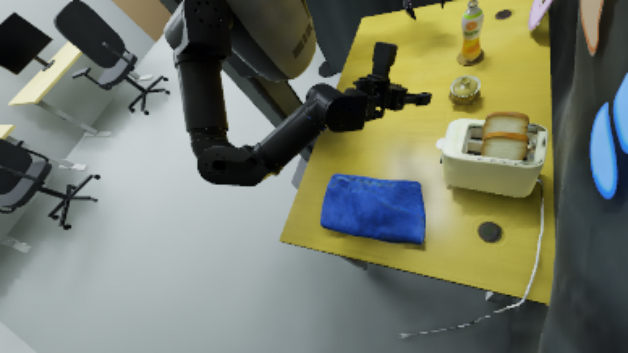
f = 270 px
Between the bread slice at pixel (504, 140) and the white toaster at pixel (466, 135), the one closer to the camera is the bread slice.
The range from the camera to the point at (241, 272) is 186.1 centimetres.
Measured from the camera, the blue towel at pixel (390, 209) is 74.4 centimetres away.
